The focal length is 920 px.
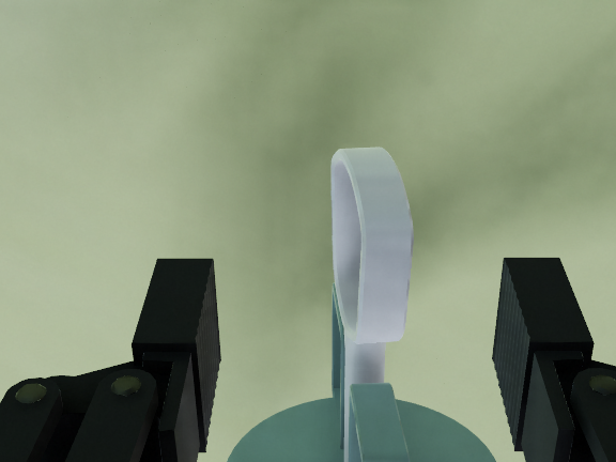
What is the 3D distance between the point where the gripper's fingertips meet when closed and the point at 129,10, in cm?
17.3

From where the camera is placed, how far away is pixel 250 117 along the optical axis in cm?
29.9

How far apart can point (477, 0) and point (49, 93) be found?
0.136 m

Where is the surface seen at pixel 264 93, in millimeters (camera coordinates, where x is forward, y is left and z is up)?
(295, 14, 44)

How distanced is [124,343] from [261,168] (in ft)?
0.298

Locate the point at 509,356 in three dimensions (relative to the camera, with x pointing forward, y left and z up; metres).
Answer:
(0.124, -0.027, -0.017)

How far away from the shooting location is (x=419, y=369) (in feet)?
1.237

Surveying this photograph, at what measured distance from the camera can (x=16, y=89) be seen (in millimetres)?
283

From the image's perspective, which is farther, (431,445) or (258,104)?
(258,104)

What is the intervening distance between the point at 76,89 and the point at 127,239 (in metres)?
0.059

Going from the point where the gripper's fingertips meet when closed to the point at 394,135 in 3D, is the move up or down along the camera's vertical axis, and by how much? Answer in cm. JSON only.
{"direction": "up", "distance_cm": 4.5}

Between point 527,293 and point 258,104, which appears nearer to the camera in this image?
point 527,293

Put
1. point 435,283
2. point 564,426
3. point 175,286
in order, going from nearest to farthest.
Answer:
point 564,426 < point 175,286 < point 435,283

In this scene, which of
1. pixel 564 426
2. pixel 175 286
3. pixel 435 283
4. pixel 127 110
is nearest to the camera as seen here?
pixel 564 426

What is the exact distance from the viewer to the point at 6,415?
0.101 m

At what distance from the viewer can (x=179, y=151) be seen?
30.3 cm

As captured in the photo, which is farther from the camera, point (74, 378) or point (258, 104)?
point (258, 104)

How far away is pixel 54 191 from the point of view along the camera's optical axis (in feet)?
1.003

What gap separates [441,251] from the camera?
0.342m

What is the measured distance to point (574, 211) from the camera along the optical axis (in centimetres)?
34.0

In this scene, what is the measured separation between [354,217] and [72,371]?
0.734ft

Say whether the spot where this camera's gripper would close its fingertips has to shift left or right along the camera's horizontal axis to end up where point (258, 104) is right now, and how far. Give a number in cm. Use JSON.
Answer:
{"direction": "left", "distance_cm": 2.3}

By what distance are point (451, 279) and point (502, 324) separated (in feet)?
0.732

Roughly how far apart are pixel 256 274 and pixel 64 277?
68 mm

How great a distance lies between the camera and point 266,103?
0.297 metres

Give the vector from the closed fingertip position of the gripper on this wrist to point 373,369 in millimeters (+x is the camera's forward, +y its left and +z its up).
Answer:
(22, -4, -11)

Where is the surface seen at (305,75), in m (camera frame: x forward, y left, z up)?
(0.293, 0.001, 0.050)
